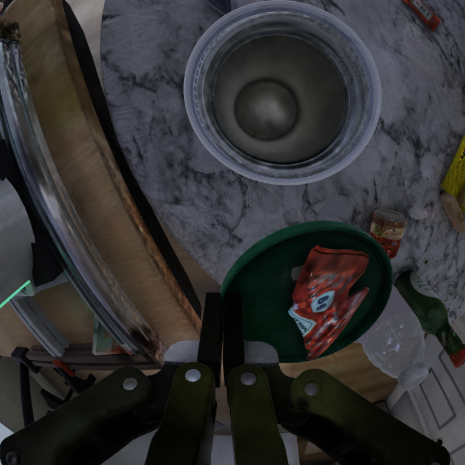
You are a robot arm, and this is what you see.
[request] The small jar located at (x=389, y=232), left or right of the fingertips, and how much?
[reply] Right 18.8 cm.
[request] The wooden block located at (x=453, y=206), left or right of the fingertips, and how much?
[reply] Right 31.7 cm.
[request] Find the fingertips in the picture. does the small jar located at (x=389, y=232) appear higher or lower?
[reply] Higher.
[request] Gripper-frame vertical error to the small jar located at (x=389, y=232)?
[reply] Down 2.7 cm.
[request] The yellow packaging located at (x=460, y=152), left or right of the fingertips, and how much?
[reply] Right 33.5 cm.
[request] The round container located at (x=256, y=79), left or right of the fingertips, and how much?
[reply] Right 2.7 cm.
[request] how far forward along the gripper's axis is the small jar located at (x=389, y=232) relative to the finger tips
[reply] 13.7 cm.
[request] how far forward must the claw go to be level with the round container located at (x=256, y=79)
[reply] 17.1 cm.
